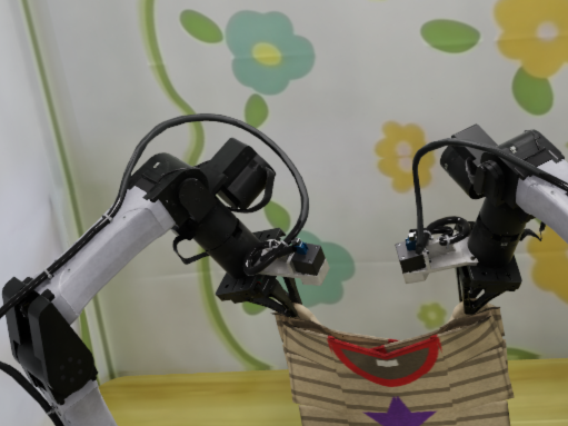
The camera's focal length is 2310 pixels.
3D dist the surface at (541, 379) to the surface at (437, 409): 0.32 metres
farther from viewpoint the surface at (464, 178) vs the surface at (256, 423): the surface at (256, 423)
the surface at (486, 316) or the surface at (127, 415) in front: the surface at (486, 316)
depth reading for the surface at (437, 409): 2.95 metres
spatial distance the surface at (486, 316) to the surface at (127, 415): 0.68 metres
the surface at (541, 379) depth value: 3.23 metres
